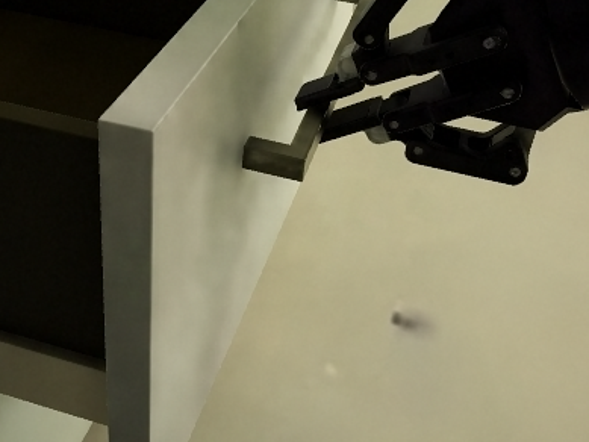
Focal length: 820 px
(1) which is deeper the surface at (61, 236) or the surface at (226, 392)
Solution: the surface at (226, 392)
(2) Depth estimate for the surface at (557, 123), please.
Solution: 164.6 cm
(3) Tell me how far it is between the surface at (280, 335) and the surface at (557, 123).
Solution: 83.8 cm
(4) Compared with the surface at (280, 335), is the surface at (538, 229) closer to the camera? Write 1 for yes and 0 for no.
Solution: 0
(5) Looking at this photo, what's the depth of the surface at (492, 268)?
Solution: 125.9 cm
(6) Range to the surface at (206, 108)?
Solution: 30.7 cm
